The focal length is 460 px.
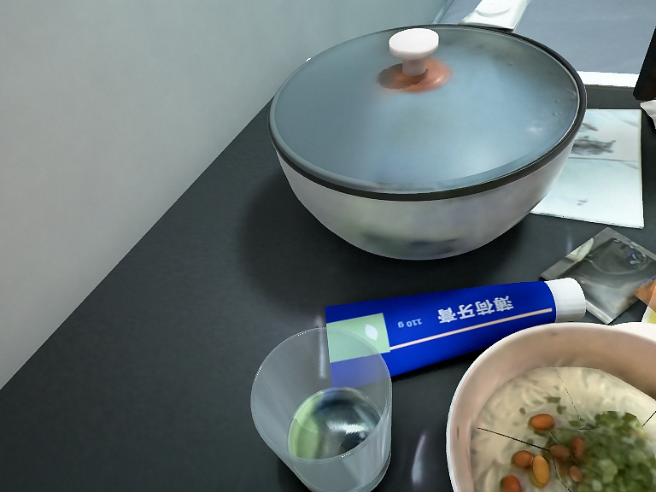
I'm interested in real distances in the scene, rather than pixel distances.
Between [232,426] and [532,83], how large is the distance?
33.0cm

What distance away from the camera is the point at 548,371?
0.28 metres

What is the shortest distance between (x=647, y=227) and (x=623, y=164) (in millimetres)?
78

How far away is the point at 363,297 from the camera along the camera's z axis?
15.09 inches

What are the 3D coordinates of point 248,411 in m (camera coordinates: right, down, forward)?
(-0.057, 0.120, 0.331)

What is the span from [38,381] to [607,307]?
1.480ft

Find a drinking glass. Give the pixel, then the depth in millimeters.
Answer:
(329, 448), 297 millimeters

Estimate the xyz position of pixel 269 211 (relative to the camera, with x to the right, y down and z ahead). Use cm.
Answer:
(-6.1, -3.6, 47.4)

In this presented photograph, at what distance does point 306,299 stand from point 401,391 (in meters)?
0.11

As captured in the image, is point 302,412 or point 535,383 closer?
point 535,383

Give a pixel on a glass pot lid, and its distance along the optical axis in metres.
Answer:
[412, 139], 0.310 metres

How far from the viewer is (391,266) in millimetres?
401

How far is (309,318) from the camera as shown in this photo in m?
0.38

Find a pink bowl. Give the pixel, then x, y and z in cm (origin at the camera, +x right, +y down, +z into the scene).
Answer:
(597, 351), at (16.5, 6.5, 28.0)

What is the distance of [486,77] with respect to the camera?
1.118 ft

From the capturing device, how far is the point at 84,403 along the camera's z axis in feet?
1.17

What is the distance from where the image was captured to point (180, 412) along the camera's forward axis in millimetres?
339

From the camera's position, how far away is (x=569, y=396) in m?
0.27

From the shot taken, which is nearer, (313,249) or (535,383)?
(535,383)

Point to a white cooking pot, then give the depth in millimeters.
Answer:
(338, 208), 332 millimeters

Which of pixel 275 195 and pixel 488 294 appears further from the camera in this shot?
pixel 275 195
